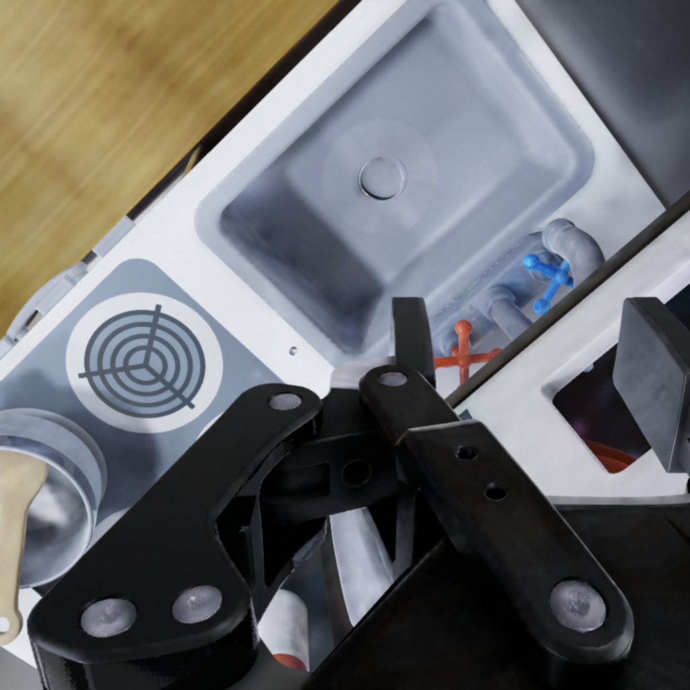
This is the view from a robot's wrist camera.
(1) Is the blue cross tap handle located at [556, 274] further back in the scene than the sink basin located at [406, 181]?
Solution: no
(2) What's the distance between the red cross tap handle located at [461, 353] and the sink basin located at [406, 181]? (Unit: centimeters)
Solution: 16.2 centimeters
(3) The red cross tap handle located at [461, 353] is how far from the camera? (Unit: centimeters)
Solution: 54.5 centimeters
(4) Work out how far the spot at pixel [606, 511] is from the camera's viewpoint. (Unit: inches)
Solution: 3.9 inches
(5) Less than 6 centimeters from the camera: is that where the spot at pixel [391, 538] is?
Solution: no
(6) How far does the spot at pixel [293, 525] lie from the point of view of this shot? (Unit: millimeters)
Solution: 128 millimeters
